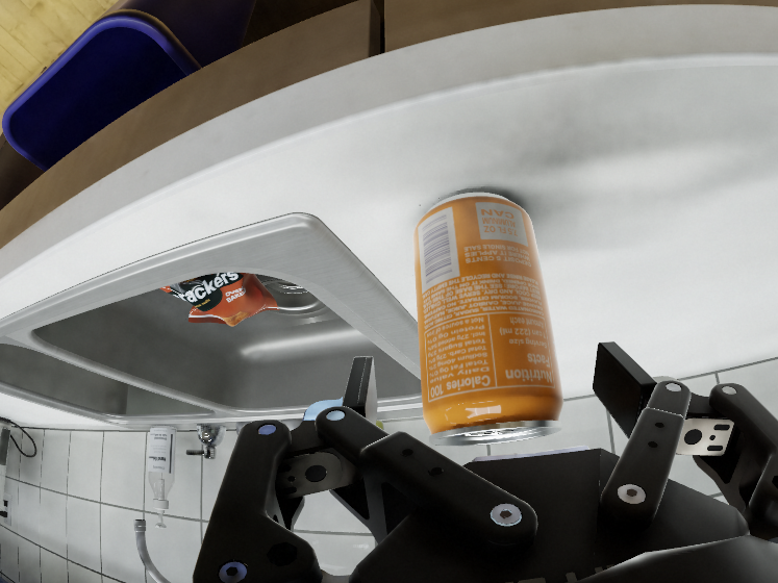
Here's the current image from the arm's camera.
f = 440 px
The orange soda can at <471, 237> sideways from the fingers: how far (cm)?
Answer:
left by 0.4
The spot at pixel <305, 268> sideways from the fingers: how far (cm)?
Answer:
left by 8.6
The spot at pixel <118, 236> sideways from the fingers: how far (cm)?
Answer:
left by 18.6
The spot at pixel <93, 279> sideways from the fingers: how far (cm)?
Answer:
left by 23.6
